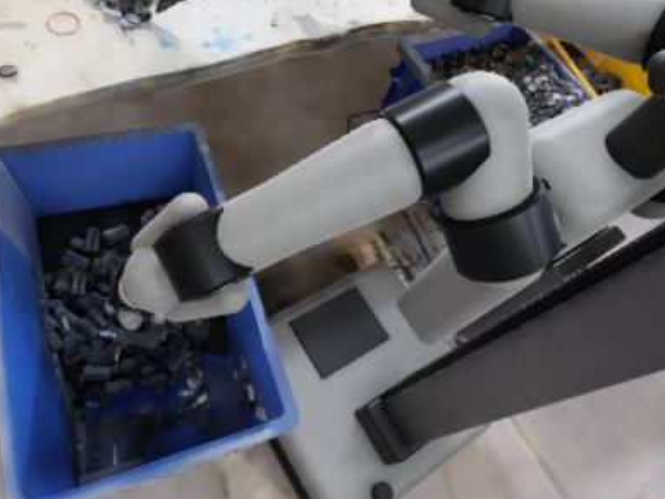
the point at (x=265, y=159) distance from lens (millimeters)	1669
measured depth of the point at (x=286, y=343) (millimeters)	1217
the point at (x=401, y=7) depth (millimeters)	990
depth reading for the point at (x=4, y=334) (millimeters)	723
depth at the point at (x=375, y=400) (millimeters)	1133
